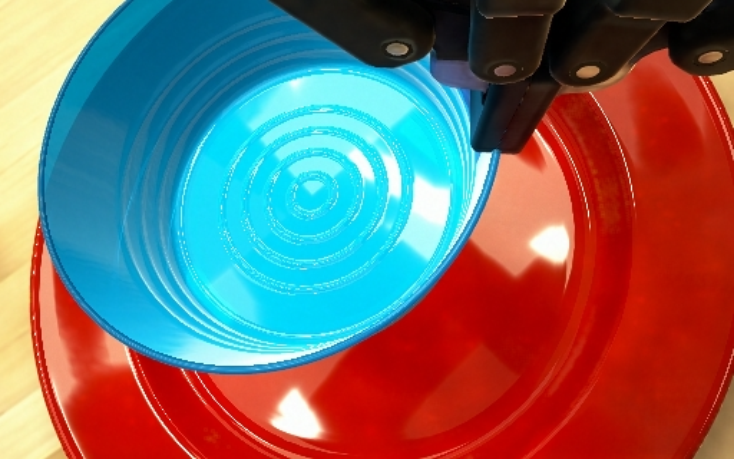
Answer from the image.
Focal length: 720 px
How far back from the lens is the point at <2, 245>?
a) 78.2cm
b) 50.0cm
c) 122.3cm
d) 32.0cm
d) 32.0cm
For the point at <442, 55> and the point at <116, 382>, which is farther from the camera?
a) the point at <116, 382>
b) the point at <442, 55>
a) the point at <116, 382>
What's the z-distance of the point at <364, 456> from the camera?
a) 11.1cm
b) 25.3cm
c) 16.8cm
b) 25.3cm
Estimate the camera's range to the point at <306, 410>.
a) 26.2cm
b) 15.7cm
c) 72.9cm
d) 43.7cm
a) 26.2cm
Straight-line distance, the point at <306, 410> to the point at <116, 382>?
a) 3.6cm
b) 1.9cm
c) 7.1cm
c) 7.1cm
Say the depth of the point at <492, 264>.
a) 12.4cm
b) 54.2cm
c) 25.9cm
c) 25.9cm
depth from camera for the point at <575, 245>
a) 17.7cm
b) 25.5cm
b) 25.5cm
